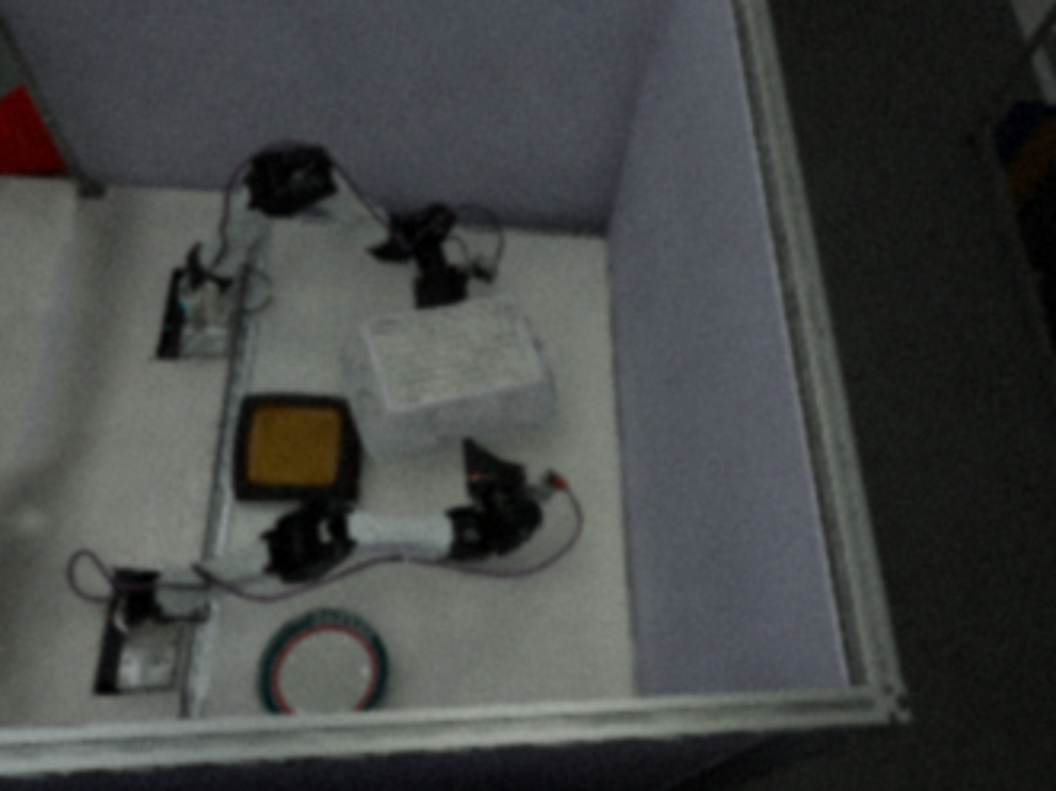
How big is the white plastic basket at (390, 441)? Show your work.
Physical size ≈ 35.3 cm
Edges: (347, 398), (544, 354)
Size in pixels = √((544 − 347)² + (398 − 354)²) = 202 px
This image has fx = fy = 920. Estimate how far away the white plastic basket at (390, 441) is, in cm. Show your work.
Depth = focal length × physical size / size in pixels = 920 × 35.3 / 202 = 160.8 cm
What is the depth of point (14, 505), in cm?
156.1
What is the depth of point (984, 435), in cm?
295.3
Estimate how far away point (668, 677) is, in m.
1.418
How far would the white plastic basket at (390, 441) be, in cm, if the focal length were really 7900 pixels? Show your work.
Depth = focal length × physical size / size in pixels = 7900 × 35.3 / 202 = 1380.5 cm
